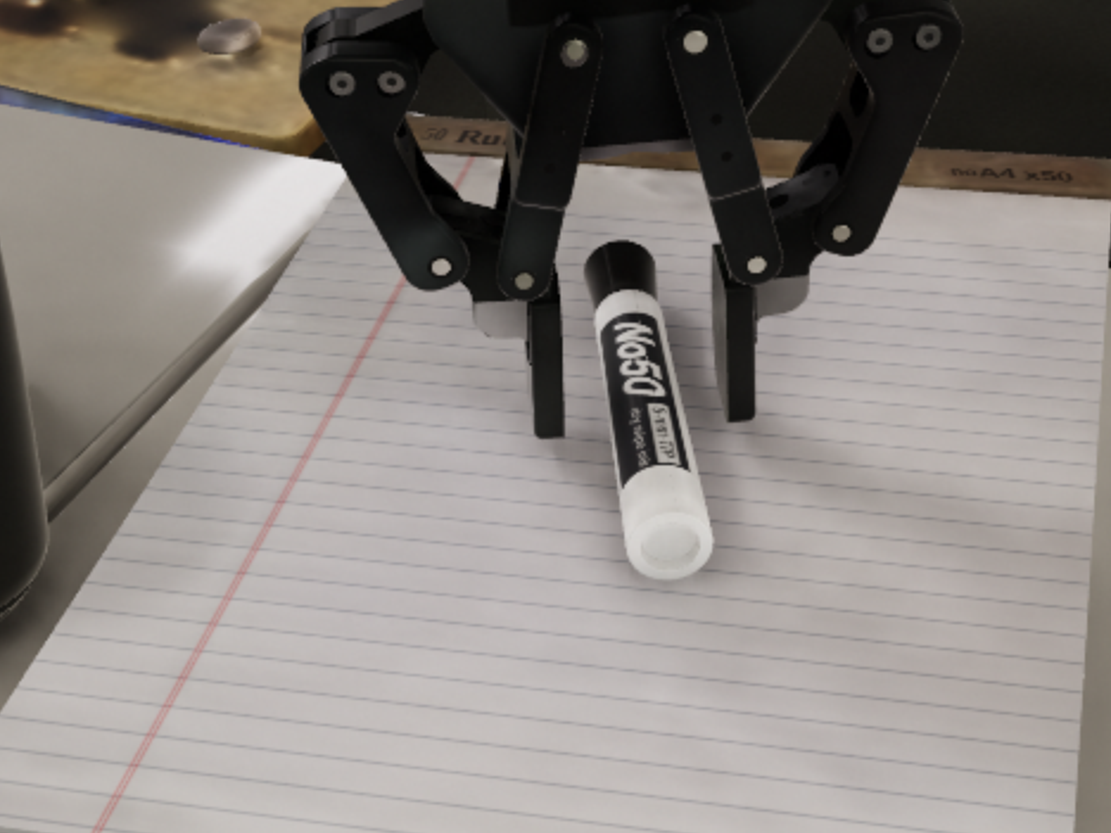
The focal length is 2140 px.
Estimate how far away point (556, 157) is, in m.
0.447
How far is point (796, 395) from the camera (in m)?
0.518
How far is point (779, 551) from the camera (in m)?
0.469
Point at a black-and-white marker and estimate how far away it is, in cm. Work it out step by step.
Position in the image: (668, 463)
Edges: (612, 440), (688, 428)
Span in the image = √((688 - 612)² + (440 - 428)²) = 77 px
Actual span ≈ 1.7 cm
Depth = focal length · actual span / span in the image = 2140 · 1.7 / 77 = 47.2 cm
